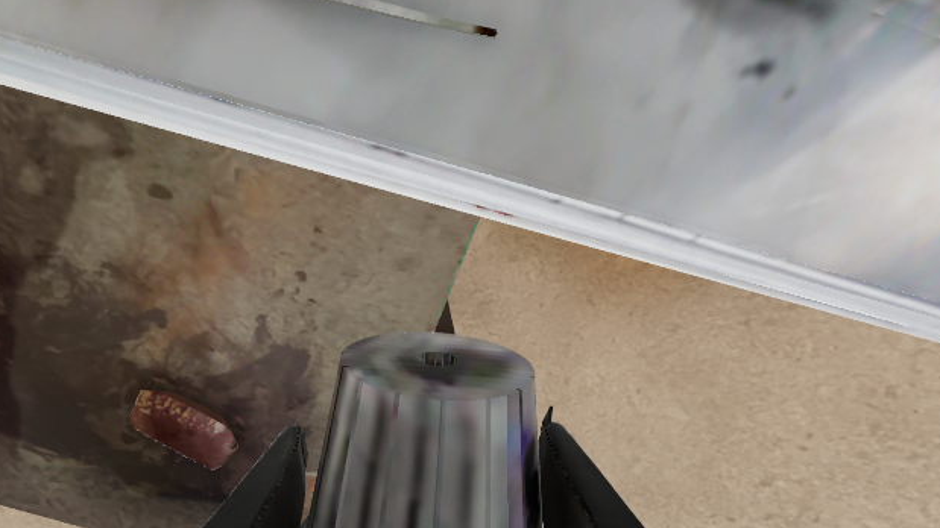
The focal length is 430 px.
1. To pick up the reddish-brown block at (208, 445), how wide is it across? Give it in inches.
2.2in
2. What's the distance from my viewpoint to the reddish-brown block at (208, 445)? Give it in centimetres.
44.1cm
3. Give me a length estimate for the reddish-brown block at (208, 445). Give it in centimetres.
10.9cm
